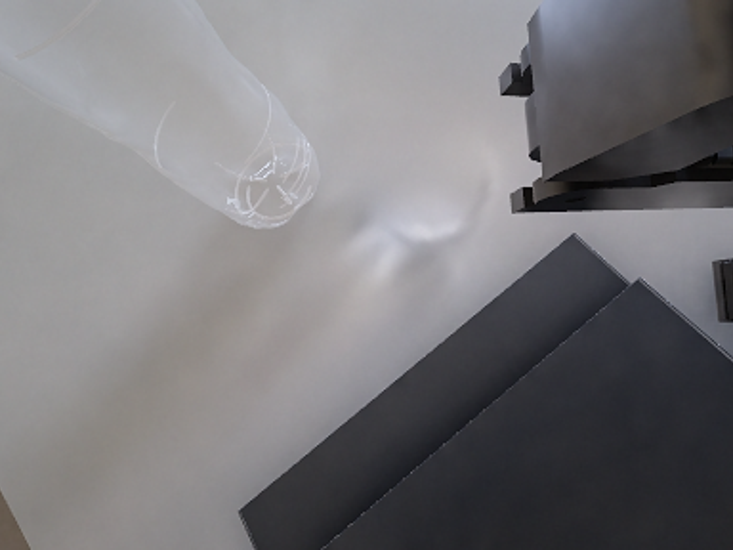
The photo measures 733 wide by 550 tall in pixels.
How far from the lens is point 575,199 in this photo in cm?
6.2

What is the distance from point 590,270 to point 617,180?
0.096 m

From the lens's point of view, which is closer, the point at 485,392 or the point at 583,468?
the point at 583,468

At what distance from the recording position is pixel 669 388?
106 millimetres

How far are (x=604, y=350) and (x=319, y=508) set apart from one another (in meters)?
0.113

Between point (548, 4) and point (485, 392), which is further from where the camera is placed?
point (485, 392)

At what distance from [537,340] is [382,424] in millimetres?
64

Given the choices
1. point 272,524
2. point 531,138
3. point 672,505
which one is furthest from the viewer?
point 272,524

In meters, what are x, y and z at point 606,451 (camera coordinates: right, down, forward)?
(0.068, 0.050, 0.107)

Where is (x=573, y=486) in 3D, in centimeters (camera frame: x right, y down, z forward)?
(5.9, 5.9, 10.8)

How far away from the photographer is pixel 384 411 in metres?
0.152

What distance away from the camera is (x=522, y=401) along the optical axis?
119 mm

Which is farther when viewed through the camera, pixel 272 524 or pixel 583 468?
pixel 272 524

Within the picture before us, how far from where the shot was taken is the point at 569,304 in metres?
0.138

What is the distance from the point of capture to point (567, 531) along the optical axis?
0.346ft

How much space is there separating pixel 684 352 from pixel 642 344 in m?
0.011

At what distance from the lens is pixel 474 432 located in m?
0.122

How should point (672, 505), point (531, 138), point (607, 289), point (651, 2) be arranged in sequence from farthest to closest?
point (607, 289) → point (672, 505) → point (531, 138) → point (651, 2)

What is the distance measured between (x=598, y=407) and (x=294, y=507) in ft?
0.369

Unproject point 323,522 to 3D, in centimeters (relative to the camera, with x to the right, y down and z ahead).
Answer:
(-1.4, 8.8, 14.8)

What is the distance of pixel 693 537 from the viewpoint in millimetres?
95

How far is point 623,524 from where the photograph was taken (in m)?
0.101
